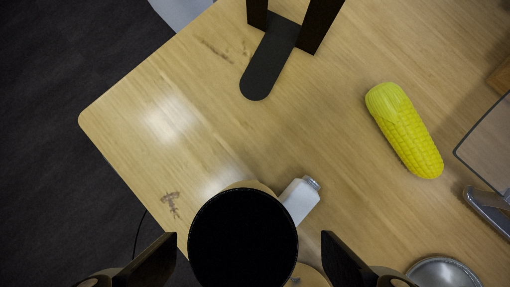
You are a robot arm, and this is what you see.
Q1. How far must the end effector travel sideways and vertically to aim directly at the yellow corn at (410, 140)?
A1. 0.204 m right, 0.074 m up

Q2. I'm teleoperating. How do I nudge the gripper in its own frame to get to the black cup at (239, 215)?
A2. 0.017 m left, 0.026 m down, 0.114 m forward

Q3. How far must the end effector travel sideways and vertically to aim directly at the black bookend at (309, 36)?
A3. 0.079 m right, 0.220 m up

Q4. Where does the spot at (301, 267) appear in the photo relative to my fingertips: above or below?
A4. below

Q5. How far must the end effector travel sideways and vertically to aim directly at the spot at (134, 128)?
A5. 0.182 m left, 0.097 m up

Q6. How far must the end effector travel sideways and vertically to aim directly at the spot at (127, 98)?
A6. 0.195 m left, 0.144 m up

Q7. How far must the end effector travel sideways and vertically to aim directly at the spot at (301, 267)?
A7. 0.065 m right, 0.093 m down

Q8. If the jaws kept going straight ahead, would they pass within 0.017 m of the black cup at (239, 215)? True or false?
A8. false

